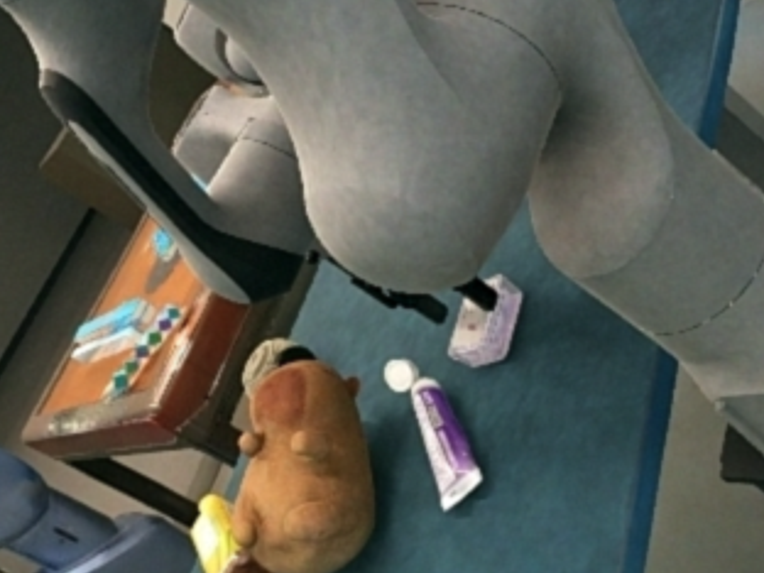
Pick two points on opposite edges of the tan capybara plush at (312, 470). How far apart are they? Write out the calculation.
Actual span: about 12.8 cm
Edge pixels: (245, 470), (372, 470)
Span in pixels = 372 - 245 = 127 px
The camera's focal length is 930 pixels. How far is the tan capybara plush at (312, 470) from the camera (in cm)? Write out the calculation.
Distance from the camera = focal length * actual span / span in pixels = 930 * 12.8 / 127 = 93.7 cm
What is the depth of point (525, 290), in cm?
95.1
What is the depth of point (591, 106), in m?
0.51
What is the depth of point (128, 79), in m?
0.62
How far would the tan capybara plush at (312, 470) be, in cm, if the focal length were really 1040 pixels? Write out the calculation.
Distance from the camera = focal length * actual span / span in pixels = 1040 * 12.8 / 127 = 104.8 cm
